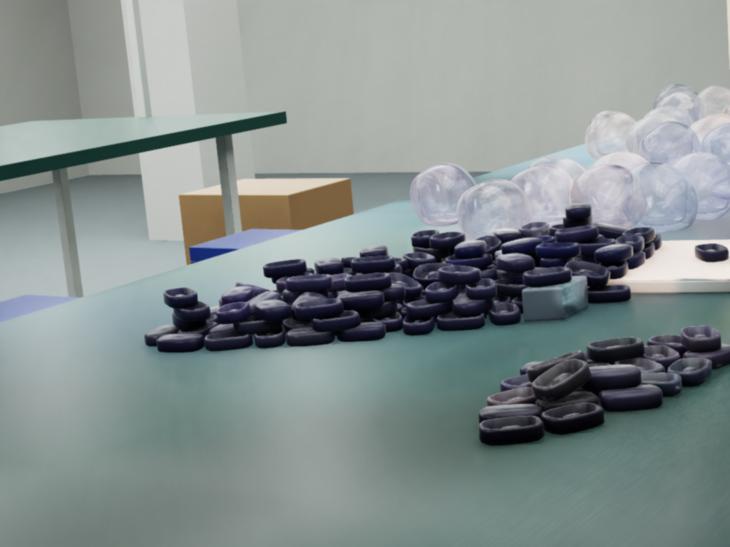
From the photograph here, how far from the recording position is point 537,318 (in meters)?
1.489

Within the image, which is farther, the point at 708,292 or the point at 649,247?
the point at 649,247

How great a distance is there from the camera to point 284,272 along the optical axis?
1.653 meters

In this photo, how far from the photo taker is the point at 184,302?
1.527 metres

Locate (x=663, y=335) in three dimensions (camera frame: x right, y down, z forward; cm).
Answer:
(27.7, 5.7, 134.0)

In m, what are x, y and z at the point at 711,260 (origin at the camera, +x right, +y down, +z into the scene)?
(0.392, -0.015, 1.636)

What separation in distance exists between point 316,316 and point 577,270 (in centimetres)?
30.9

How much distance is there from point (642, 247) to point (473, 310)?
28.8cm

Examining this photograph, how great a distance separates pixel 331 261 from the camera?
67.85 inches

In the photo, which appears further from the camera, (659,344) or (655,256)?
(655,256)

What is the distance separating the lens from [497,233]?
1.814 meters

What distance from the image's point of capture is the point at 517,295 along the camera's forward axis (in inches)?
61.21

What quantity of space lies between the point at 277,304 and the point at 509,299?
0.250 meters

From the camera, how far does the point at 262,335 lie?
1525mm

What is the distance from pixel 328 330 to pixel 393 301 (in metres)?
0.096

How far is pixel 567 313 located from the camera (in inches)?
58.69

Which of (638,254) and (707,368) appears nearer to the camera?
(707,368)
